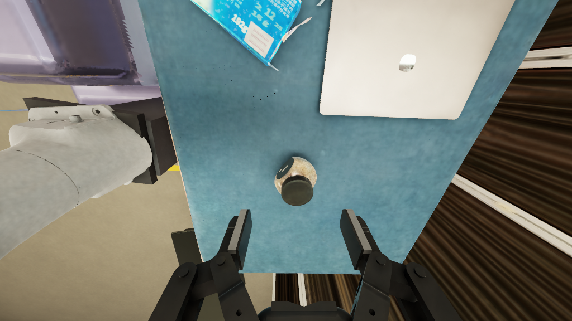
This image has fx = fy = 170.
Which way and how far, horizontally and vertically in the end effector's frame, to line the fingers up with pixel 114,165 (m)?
left 0.323 m; down 0.048 m
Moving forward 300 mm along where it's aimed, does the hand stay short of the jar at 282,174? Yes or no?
no
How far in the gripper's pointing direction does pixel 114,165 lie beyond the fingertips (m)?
0.163 m
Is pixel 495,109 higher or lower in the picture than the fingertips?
higher
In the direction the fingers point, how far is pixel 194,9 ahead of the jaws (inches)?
10.4 in
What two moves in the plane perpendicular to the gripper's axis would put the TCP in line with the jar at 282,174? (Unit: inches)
left 0.6 in; down 3.7 in
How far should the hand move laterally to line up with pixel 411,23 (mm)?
right 207 mm
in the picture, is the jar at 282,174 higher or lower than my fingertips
higher
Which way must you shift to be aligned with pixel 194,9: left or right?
left
